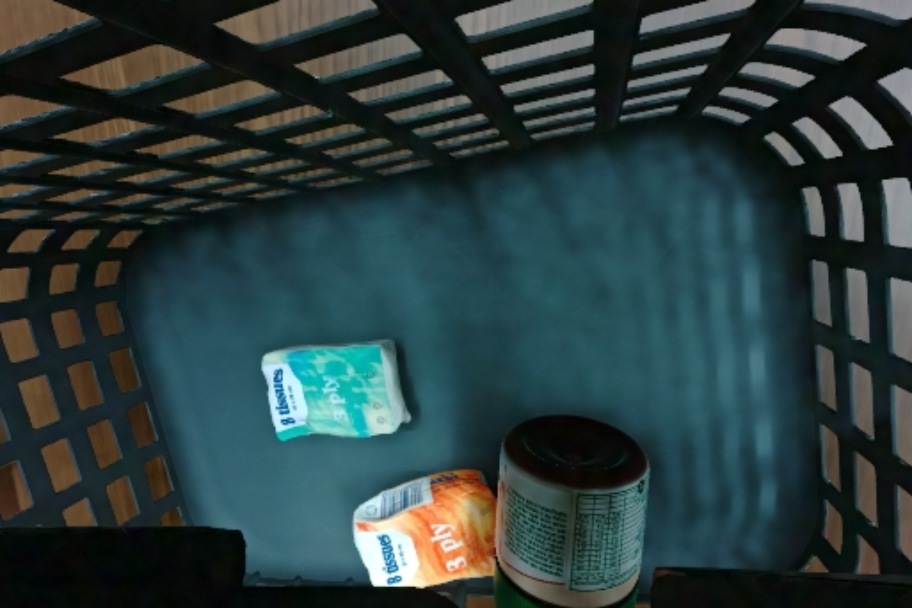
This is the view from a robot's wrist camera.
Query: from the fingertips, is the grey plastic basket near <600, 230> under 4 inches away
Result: no
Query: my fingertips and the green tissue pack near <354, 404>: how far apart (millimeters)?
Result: 162
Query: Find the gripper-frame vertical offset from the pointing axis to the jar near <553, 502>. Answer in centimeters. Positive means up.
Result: -1.3
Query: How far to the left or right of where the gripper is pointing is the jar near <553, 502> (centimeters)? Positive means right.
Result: 4.1
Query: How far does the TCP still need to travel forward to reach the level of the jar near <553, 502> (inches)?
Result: 3.7
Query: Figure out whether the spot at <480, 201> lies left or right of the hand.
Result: right
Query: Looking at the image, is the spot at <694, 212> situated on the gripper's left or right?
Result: right
